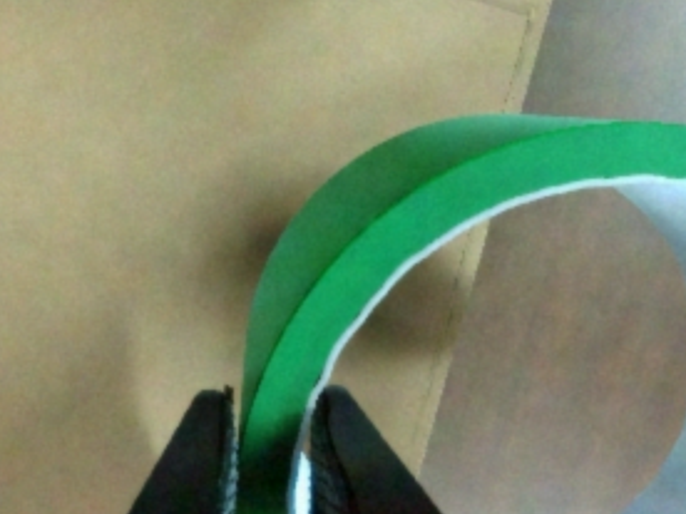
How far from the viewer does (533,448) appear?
11.50 inches

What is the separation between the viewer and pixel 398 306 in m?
0.172

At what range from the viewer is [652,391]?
11.56 inches

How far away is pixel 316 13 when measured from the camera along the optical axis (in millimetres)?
159

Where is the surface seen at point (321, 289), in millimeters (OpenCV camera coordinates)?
(-3, 3, 83)

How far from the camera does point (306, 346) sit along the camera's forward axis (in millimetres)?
84

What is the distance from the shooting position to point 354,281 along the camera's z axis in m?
0.083

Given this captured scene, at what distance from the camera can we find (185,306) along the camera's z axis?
0.545ft

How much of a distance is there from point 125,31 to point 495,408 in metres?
0.198

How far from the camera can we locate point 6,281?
161 mm

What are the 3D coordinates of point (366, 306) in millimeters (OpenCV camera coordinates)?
(2, 5, 84)

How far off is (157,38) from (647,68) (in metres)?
0.195

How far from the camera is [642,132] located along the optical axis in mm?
83

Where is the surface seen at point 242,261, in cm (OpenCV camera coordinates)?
(-2.3, 0.0, 16.6)
